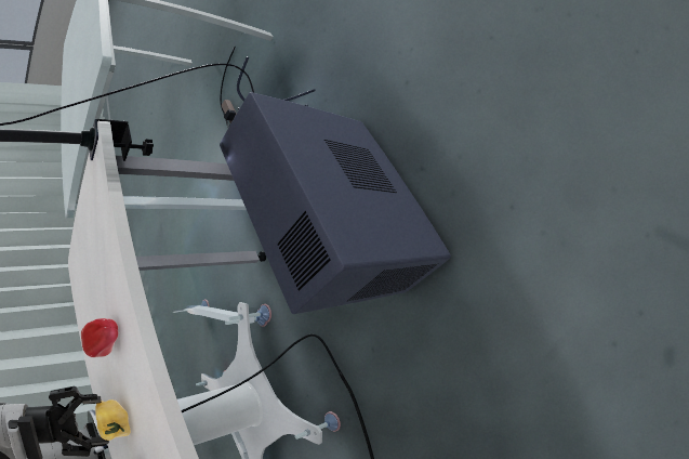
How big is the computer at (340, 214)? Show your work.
Physical size ~ 53.0 cm
Edges: (290, 101), (377, 298)
Size in pixels = sqrt((377 - 290)**2 + (298 - 101)**2) = 215 px
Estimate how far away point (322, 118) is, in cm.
100.3
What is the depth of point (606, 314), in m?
0.671
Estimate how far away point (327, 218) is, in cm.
74.2
